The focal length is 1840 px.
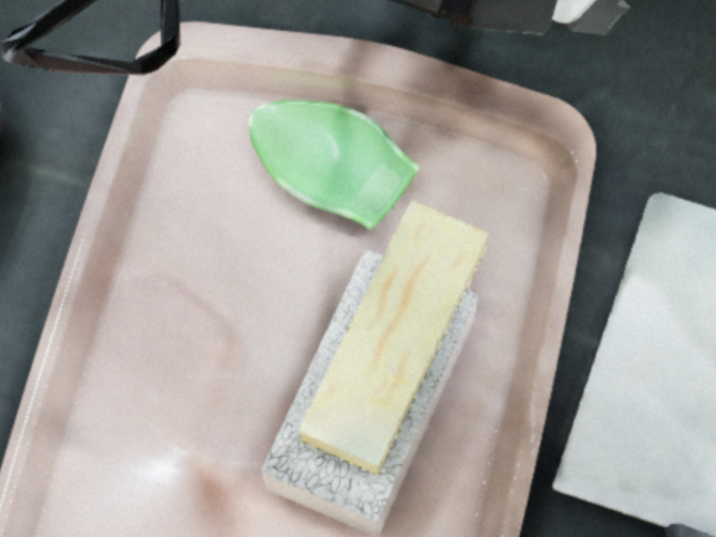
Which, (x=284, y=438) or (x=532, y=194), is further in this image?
(x=532, y=194)

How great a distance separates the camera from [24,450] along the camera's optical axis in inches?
21.11

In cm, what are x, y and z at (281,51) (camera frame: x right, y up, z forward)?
(-2.4, 6.8, 58.0)

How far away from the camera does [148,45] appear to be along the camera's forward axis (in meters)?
0.581

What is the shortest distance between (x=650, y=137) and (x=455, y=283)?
9.7 centimetres

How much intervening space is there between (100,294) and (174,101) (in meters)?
0.069

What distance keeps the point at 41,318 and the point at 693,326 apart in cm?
19.8

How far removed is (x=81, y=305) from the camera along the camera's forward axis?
0.554 meters

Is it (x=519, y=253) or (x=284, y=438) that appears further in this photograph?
(x=519, y=253)

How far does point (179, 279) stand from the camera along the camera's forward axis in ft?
1.854

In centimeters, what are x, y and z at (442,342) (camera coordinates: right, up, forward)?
(2.4, -2.1, 53.4)

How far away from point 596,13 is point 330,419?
0.133 meters

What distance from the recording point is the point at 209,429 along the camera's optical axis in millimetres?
548

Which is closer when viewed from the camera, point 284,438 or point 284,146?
point 284,438

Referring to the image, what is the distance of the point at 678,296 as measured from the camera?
1.831 feet

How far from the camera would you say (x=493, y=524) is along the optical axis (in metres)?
0.531

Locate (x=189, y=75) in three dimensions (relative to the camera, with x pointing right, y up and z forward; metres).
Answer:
(-0.053, 0.061, 0.583)

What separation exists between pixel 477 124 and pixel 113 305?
126 mm

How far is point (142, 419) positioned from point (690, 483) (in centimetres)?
16.2

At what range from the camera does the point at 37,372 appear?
0.544m

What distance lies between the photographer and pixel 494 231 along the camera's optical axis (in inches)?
22.39
